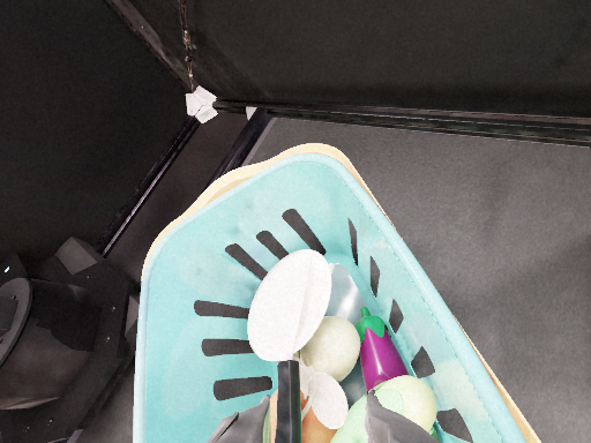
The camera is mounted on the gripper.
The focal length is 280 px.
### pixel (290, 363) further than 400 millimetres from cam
No

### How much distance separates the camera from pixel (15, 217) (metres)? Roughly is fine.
Its depth is about 0.41 metres.

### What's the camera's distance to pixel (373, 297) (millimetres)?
Maybe 254 millimetres.

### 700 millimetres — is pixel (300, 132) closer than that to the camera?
Yes

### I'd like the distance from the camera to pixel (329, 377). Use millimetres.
200 millimetres.

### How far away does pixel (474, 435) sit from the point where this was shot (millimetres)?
126 millimetres or so.

